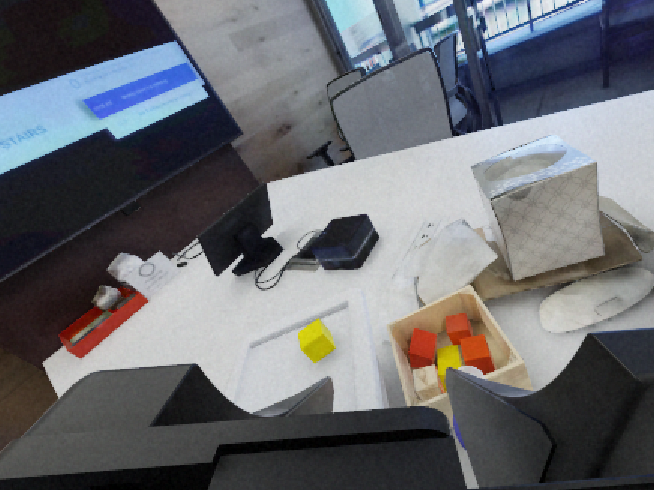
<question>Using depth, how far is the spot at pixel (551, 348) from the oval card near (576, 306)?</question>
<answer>3 in</answer>
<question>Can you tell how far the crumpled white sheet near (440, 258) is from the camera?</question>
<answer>17 in</answer>
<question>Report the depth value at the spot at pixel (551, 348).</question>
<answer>13 in</answer>
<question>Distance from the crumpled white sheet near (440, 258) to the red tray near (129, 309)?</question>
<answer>46 in</answer>
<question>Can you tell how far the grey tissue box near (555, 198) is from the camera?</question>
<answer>12 in</answer>
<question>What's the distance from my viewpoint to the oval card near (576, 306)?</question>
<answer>13 in</answer>
